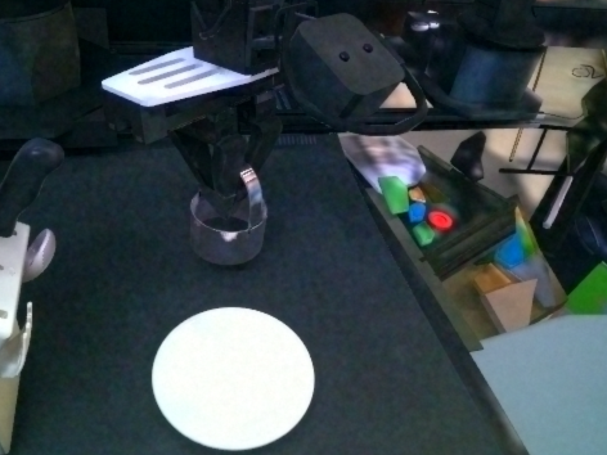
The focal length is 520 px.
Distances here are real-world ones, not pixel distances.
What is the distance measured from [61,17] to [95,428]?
34.0 centimetres

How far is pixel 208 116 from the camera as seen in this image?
300 millimetres

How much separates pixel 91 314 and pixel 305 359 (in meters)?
0.147

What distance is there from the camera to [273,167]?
1.661 ft

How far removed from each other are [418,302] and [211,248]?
164 millimetres

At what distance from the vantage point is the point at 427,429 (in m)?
0.322

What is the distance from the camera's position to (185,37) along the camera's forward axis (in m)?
0.694

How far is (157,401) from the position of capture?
29.4 centimetres

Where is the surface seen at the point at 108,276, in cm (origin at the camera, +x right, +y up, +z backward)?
(-14.2, -3.6, -37.1)

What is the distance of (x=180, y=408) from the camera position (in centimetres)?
29.7

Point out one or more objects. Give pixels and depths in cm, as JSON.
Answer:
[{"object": "silver biscuit cutter", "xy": [235, 244], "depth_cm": 36.3}, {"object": "white plate", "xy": [237, 386], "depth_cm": 31.9}]

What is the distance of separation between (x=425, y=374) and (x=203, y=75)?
0.239 metres

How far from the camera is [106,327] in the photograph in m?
0.339

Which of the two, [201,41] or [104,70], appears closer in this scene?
[201,41]

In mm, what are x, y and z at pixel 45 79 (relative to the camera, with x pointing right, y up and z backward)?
(-225, 129, -443)

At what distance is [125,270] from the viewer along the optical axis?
37.8 cm

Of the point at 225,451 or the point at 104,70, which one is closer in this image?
the point at 225,451
